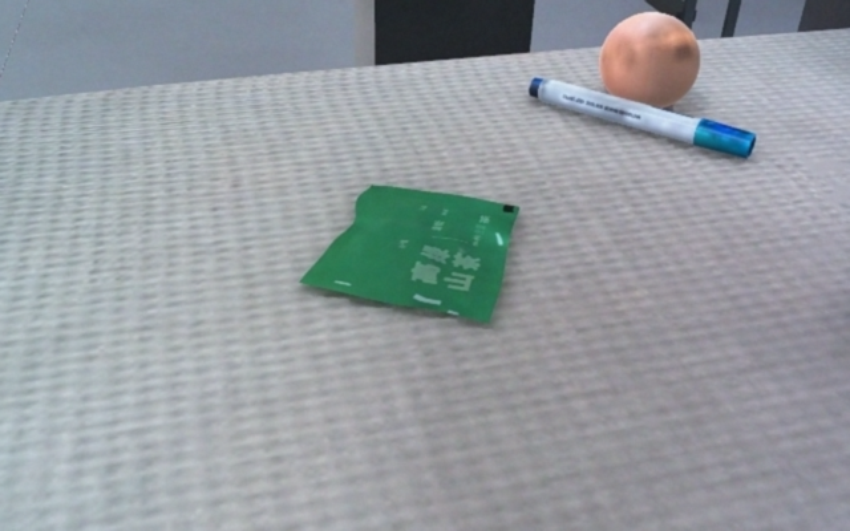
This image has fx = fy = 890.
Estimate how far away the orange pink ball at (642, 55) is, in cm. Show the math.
Real span ≈ 6.0 cm
Opposite edges: (603, 45), (698, 70)
Apparent span = √((698 - 603)² + (70 - 45)²) = 98 px
Depth = focal length × real span / apparent span = 890 × 6.0 / 98 = 54.5 cm
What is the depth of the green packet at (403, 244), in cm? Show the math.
Real span ≈ 8.1 cm
Opposite edges: (342, 232), (504, 264)
Apparent span = √((504 - 342)² + (264 - 232)²) = 165 px
Depth = focal length × real span / apparent span = 890 × 8.1 / 165 = 43.7 cm
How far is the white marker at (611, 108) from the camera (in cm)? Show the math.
Real span ≈ 10.9 cm
Opposite edges: (530, 86), (695, 131)
Apparent span = √((695 - 530)² + (131 - 86)²) = 171 px
Depth = focal length × real span / apparent span = 890 × 10.9 / 171 = 56.7 cm
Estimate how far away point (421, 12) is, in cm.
75.5
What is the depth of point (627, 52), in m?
0.535
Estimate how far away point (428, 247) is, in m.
0.426
